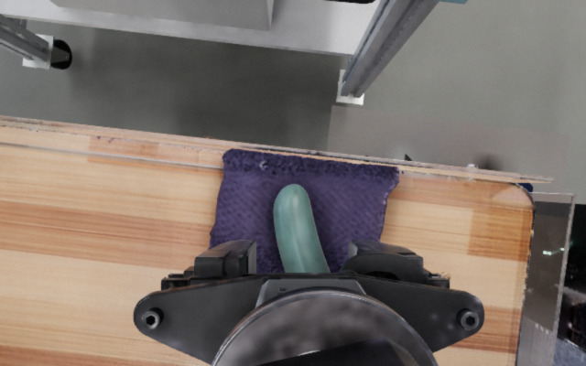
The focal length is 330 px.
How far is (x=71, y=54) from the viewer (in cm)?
72.0

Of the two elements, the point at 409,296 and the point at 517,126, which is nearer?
the point at 409,296

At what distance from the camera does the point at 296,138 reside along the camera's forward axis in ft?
2.402

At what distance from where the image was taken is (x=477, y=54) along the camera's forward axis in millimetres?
737

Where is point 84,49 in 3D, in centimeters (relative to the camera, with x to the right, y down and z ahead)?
(-46.3, -29.6, 72.7)

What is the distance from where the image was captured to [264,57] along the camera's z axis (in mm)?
732

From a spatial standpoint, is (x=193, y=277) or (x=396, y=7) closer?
(x=193, y=277)

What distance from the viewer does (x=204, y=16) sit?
0.508m

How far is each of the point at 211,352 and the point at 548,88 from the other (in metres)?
0.919

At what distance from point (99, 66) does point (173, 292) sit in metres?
0.801

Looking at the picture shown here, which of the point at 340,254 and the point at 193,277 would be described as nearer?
the point at 193,277

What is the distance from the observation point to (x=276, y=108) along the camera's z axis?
732 mm

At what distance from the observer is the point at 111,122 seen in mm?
728

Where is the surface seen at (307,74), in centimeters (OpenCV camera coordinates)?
(3.2, -24.3, 73.3)

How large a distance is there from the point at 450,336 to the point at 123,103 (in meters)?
0.793

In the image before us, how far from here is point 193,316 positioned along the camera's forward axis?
0.095m

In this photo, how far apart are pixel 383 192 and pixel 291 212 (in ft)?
0.197
